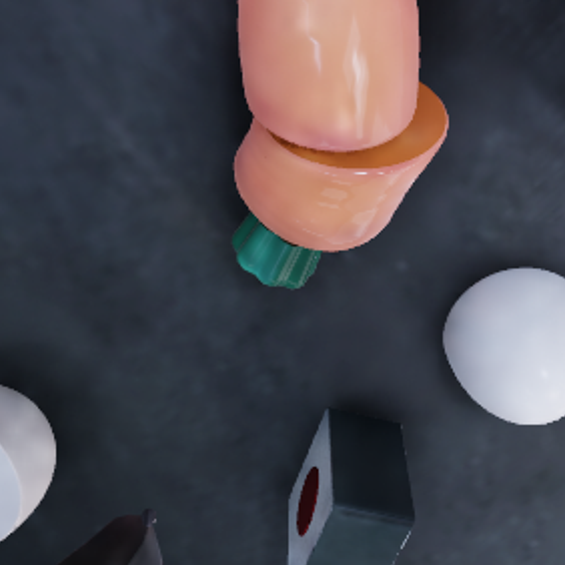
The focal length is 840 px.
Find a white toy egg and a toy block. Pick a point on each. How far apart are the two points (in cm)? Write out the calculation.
White toy egg: pixel (543, 359), depth: about 19.0 cm
Toy block: pixel (373, 495), depth: about 20.3 cm
Difference in the image plane: about 5.1 cm
Depth difference = 20.3 - 19.0 = 1.3 cm
Straight-line distance = sqrt(difference in the image plane^2 + depth difference^2) = sqrt(5.1^2 + 1.3^2) = 5.3 cm
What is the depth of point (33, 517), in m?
0.237
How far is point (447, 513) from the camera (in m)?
0.254
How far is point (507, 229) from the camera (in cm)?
20.2
